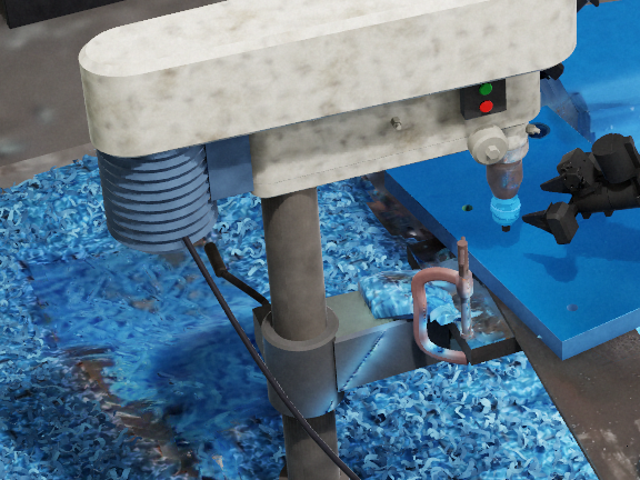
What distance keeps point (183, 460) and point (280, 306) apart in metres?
0.619

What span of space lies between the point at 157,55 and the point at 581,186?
779mm

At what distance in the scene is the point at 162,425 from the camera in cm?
504.8

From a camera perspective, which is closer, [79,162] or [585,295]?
[585,295]

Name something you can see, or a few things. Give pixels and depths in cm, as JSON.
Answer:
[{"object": "clamp screw", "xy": [463, 273], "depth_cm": 439.1}]

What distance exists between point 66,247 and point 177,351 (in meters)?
0.479

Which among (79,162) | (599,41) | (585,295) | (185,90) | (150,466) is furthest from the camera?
(79,162)

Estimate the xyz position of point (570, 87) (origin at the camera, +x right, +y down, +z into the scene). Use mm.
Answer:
(480, -293, 5162)

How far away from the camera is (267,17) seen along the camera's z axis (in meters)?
4.098

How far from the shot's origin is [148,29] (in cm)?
409.2

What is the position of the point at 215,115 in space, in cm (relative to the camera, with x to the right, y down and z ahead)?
(-16.0, -19.0, 410.4)

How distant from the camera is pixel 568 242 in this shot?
4384mm

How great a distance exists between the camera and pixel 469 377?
510.9cm

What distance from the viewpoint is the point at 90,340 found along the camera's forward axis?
17.395ft

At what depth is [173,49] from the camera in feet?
13.272

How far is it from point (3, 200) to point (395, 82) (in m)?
1.712

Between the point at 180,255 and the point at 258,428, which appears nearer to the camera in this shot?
the point at 258,428

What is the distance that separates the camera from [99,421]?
199.22 inches
